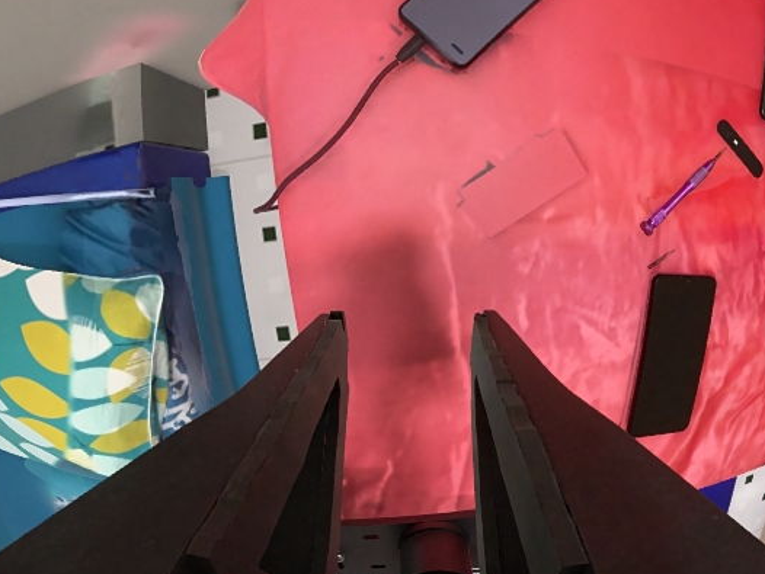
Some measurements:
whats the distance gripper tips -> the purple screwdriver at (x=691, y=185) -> 37.0 centimetres
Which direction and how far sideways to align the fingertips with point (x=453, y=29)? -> Right: 2.4 centimetres
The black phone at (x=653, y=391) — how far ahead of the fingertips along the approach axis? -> 17.3 centimetres
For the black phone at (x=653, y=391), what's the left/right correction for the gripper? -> Right: 21.6 centimetres
